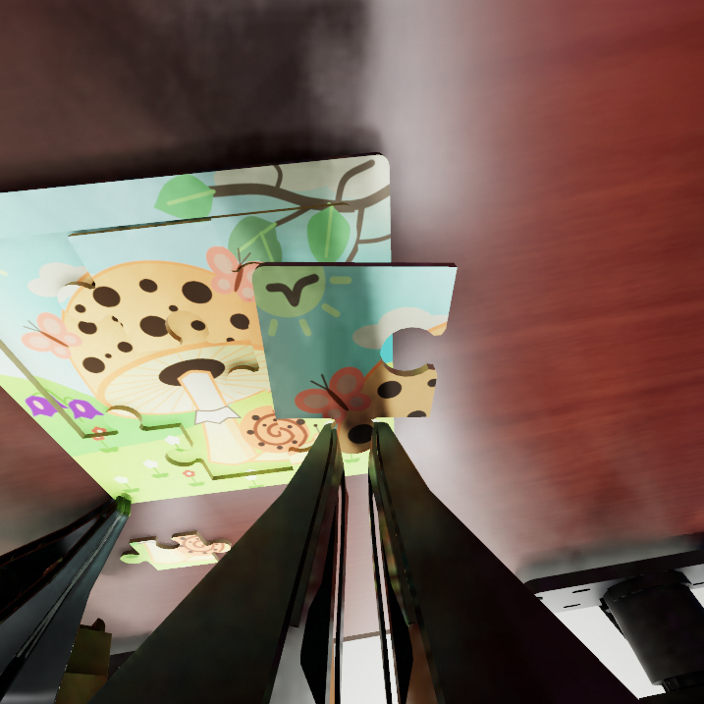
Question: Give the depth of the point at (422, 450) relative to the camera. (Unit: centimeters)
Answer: 18.1cm

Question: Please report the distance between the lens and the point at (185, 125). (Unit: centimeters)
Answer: 9.3cm

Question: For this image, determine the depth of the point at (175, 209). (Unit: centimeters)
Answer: 9.9cm

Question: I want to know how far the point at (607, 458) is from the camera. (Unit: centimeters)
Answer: 20.0cm

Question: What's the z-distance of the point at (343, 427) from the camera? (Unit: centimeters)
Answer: 9.2cm

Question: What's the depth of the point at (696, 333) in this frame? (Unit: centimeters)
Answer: 14.8cm

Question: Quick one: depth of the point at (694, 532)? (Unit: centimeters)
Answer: 27.8cm

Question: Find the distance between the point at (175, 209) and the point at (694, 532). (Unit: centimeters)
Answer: 43.1cm

